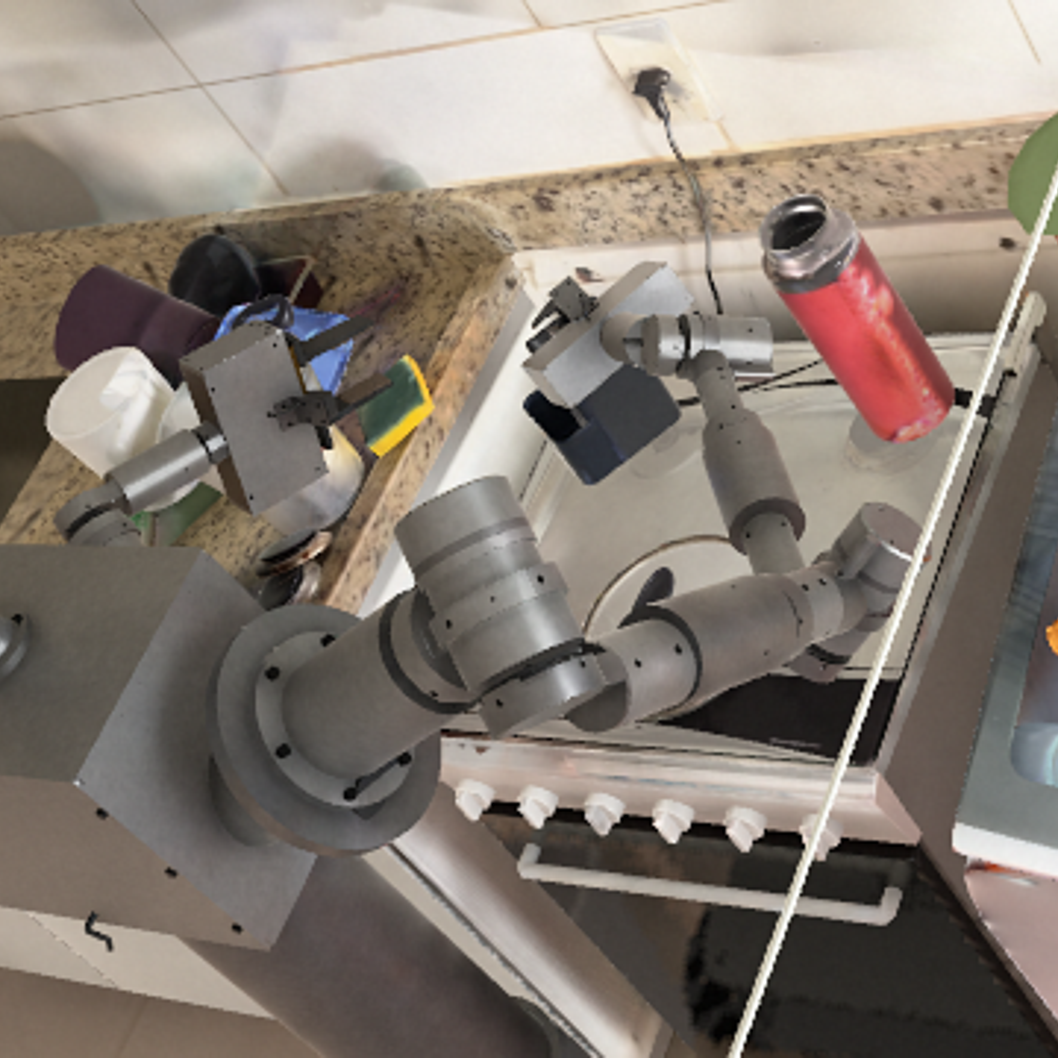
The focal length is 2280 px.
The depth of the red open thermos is 6 ft.
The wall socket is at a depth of 7 ft.
